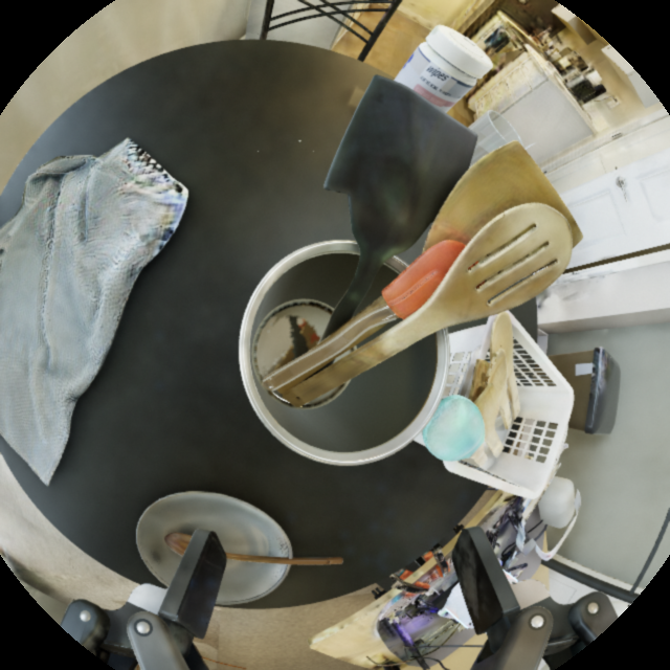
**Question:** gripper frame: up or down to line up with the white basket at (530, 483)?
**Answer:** down

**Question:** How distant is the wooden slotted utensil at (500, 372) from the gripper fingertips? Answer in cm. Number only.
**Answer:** 26.5

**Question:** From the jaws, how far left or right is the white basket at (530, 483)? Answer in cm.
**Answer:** 31.7 to the right

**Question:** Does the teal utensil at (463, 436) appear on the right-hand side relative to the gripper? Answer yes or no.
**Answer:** Yes.

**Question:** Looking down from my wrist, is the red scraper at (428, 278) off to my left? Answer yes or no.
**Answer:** No.

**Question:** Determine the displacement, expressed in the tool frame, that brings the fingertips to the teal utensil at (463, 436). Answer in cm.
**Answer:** 10.9 to the right, 4.2 down, 11.7 forward

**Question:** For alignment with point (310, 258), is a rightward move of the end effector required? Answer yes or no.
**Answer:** No.

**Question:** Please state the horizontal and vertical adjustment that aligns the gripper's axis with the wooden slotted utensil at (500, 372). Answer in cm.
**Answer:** 18.6 to the right, 1.2 down

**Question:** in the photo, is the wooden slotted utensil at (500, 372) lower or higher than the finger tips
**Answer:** Higher.

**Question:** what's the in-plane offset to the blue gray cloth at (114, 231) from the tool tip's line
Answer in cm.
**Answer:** 26.6 to the left, 15.7 up

